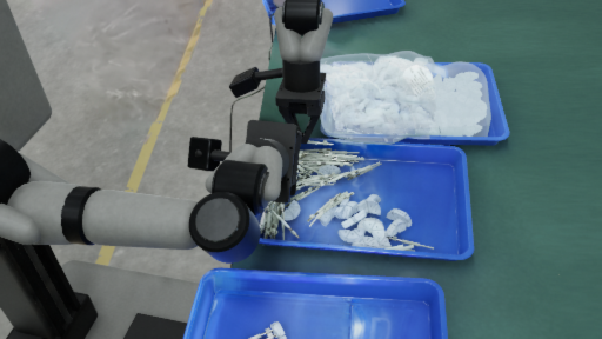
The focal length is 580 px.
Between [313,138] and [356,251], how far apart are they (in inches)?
10.42

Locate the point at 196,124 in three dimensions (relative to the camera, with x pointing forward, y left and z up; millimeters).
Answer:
(2282, 410, 178)

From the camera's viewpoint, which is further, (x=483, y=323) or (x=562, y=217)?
(x=562, y=217)

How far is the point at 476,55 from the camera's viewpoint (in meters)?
1.253

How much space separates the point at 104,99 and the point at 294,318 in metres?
1.918

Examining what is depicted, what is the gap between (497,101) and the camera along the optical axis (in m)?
1.075

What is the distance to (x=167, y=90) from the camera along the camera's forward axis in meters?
2.472

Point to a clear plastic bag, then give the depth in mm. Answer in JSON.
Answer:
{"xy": [372, 90], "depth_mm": 1077}

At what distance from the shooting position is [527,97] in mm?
1133

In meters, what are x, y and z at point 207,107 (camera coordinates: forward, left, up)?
(2.361, 0.381, 0.252)

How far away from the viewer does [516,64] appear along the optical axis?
122.1 cm

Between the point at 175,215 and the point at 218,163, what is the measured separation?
17.2 centimetres

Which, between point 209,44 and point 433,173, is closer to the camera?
point 433,173

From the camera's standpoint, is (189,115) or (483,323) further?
(189,115)

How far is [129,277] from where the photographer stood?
58.90 inches

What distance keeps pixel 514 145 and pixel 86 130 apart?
1.762 meters

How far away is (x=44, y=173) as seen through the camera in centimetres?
66.8

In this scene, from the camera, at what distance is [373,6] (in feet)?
4.728
